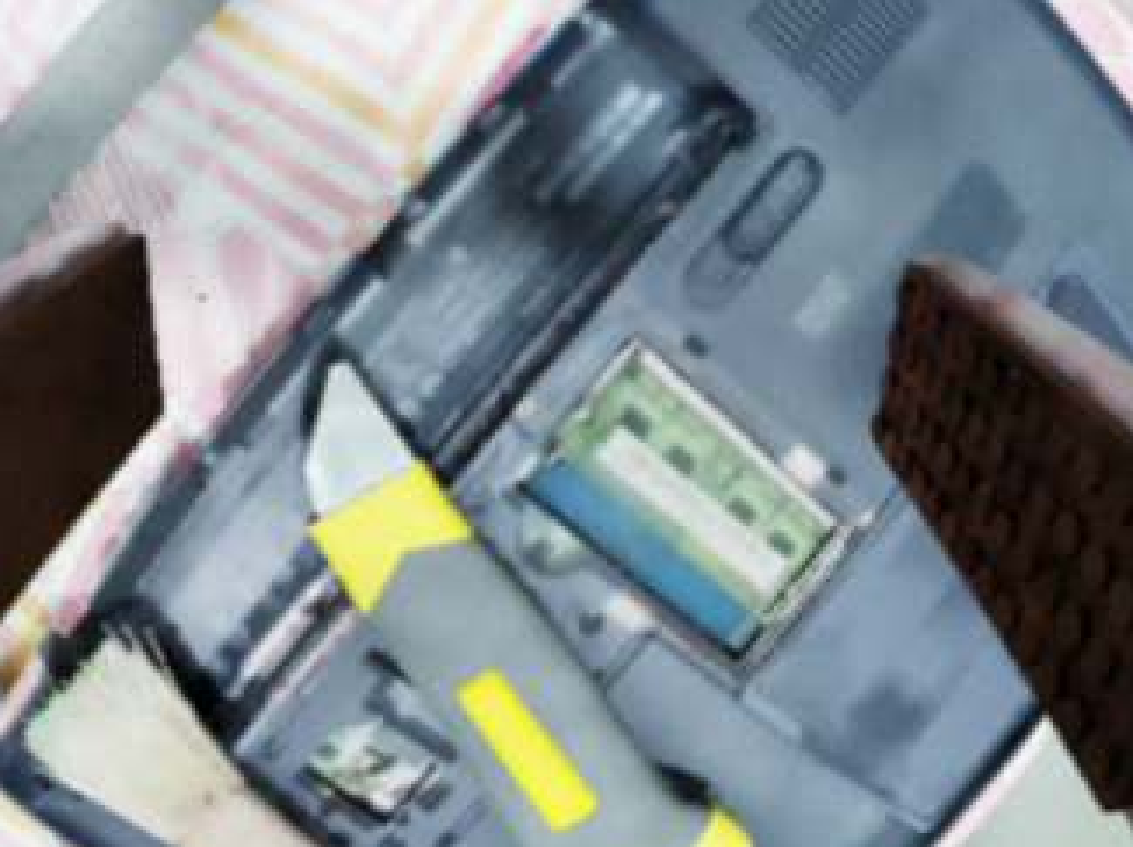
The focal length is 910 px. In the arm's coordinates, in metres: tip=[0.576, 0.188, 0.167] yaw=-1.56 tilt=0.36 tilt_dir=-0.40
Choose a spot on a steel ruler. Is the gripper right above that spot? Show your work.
Steel ruler: pixel (40, 151)
Spot straight below the gripper: (458, 300)
Gap right in the image ≈ -0.106 m
Gap up in the image ≈ 0.035 m
Image right, in the arm's axes = (cos(yaw), sin(yaw)) = (cos(-1.56), sin(-1.56)) = (0.011, -1.000)
Image up, in the arm's axes = (-sin(yaw), cos(yaw)) = (1.000, 0.011)
Move = gap right · image right + gap up · image up = -0.106 · (0.011, -1.000) + 0.035 · (1.000, 0.011) = (0.034, 0.106) m
New position = tip + move = (0.576, 0.188) + (0.034, 0.106) = (0.610, 0.294) m
Distance to move = √(0.034² + 0.106²) = 0.111 m
Lined up (within 0.02 m)? 0.111 ≥ 0.02, so no
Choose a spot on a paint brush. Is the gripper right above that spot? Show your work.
Paint brush: pixel (130, 740)
Spot straight below the gripper: (458, 300)
Gap right in the image ≈ -0.071 m
Gap up in the image ≈ -0.095 m
Image right, in the arm's axes = (cos(yaw), sin(yaw)) = (cos(-1.56), sin(-1.56)) = (0.011, -1.000)
Image up, in the arm's axes = (-sin(yaw), cos(yaw)) = (1.000, 0.011)
Move = gap right · image right + gap up · image up = -0.071 · (0.011, -1.000) + (-0.095) · (1.000, 0.011) = (-0.096, 0.070) m
New position = tip + move = (0.576, 0.188) + (-0.096, 0.070) = (0.480, 0.258) m
Distance to move = √((-0.096)² + 0.070²) = 0.119 m
Lined up (within 0.02 m)? 0.119 ≥ 0.02, so no
